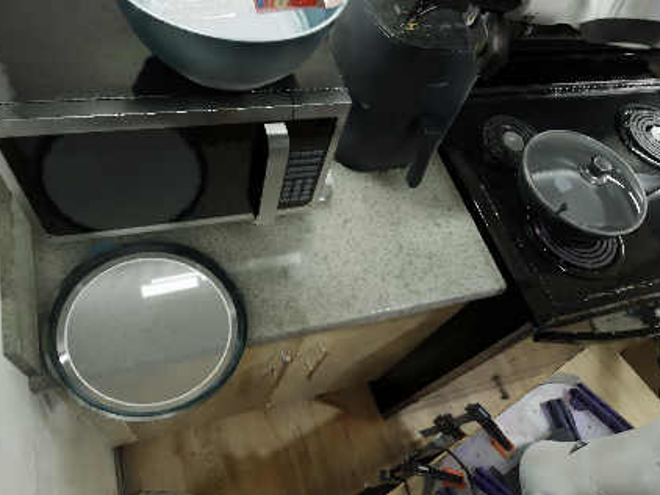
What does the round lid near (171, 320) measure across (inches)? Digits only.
12.2
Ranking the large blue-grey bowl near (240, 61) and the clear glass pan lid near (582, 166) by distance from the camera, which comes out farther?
clear glass pan lid
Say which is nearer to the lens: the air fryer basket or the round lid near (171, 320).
round lid
